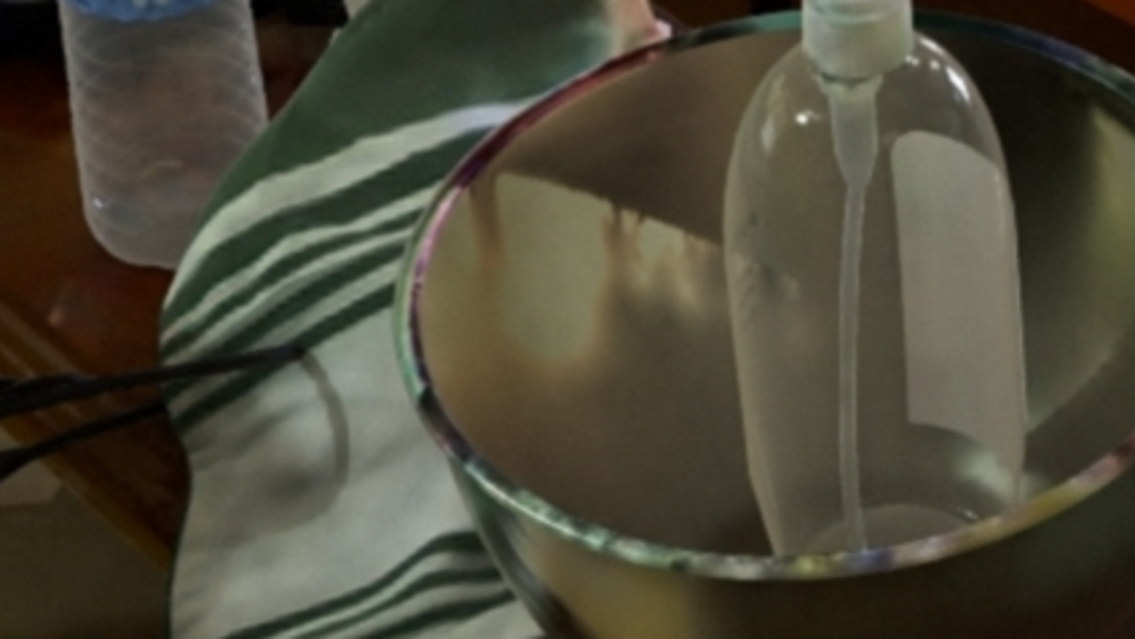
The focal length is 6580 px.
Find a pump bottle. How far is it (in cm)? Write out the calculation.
Location: (817, 264)
Edge pixels: (725, 218), (1008, 190)
Apparent span = sqrt((1008 - 725)**2 + (218 - 190)**2) = 284 px
Real span ~ 8.3 cm
Distance from the camera = focal length * real span / apparent span = 6580 * 8.3 / 284 = 192.3 cm
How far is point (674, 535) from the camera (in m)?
2.042
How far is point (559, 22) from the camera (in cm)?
212.2
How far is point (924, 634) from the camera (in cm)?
186.6
